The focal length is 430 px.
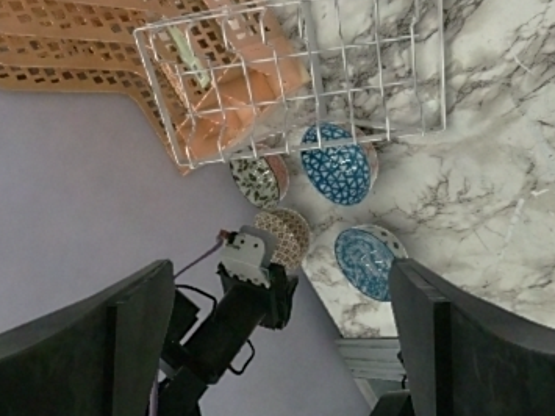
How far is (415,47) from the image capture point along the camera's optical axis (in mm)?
448

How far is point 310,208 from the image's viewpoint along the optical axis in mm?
727

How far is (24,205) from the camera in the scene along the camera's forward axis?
0.697 m

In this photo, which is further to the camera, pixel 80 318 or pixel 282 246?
pixel 282 246

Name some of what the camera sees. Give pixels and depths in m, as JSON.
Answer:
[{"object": "white wire dish rack", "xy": [307, 16], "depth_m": 0.526}]

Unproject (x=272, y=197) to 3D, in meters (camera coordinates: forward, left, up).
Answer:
(0.736, 0.000, 0.022)

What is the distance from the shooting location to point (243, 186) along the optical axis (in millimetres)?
753

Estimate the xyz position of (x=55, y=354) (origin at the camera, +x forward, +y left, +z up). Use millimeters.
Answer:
(87, 40, -27)

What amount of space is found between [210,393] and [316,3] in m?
0.633

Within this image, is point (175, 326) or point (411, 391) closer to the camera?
point (411, 391)

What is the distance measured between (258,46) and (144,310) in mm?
487

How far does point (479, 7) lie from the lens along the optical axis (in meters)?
0.379

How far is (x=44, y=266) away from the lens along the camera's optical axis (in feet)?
2.272

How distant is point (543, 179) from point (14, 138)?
0.737m

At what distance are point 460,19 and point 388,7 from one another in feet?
0.279

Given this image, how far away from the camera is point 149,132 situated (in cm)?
80.7

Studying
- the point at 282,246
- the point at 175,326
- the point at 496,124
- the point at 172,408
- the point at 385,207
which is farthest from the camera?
the point at 282,246

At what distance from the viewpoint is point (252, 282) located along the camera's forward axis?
0.548m
